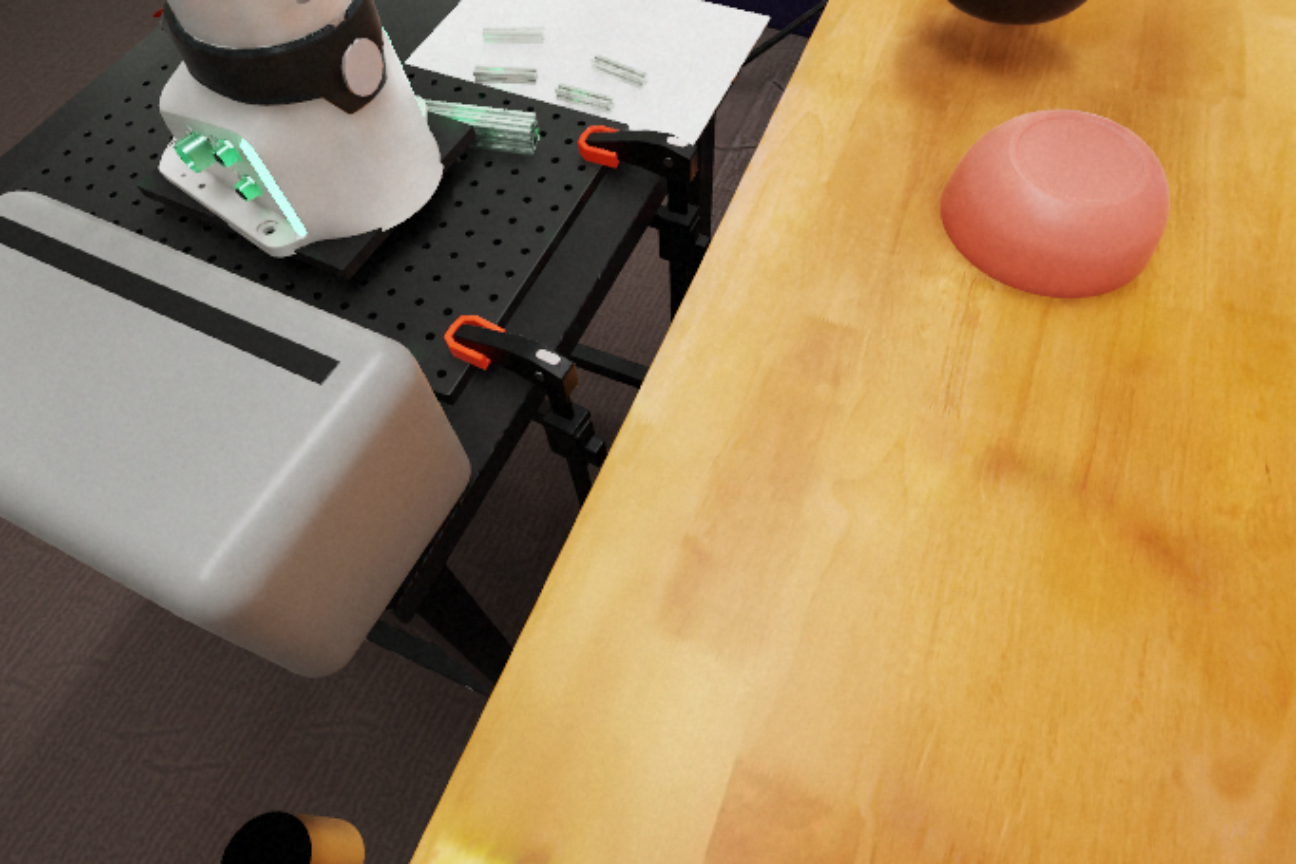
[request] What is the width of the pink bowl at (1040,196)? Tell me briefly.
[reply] Width-wise, the pink bowl at (1040,196) comes in at 15.8 cm.
